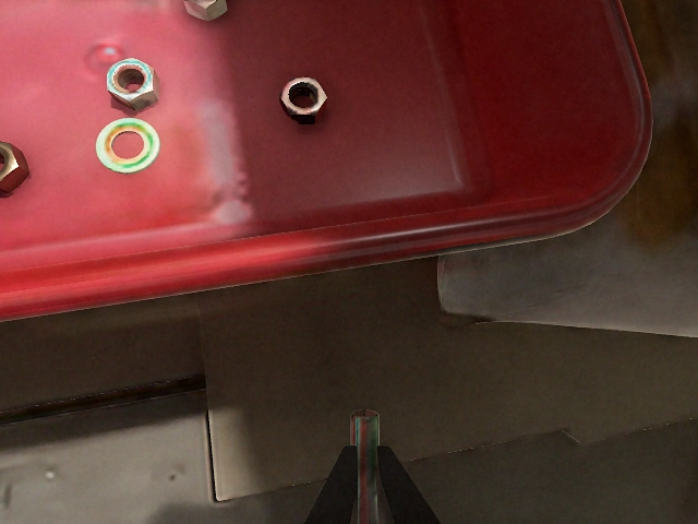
Checking pixel [492, 242] against the washer at [125, 126], the farther from the camera turns out to be the washer at [125, 126].
In this image, the depth of pixel [324, 443] is roughly 8 inches.
The direct distance between the washer at [125, 126] and pixel [425, 349] works out to 6 inches.
Measured from the camera, the farther of pixel [418, 202] and pixel [396, 431] is pixel [396, 431].
Measured from the camera, the nut at [288, 105] is 4 inches away.
Measured from the camera, pixel [584, 448] is 8 inches away.
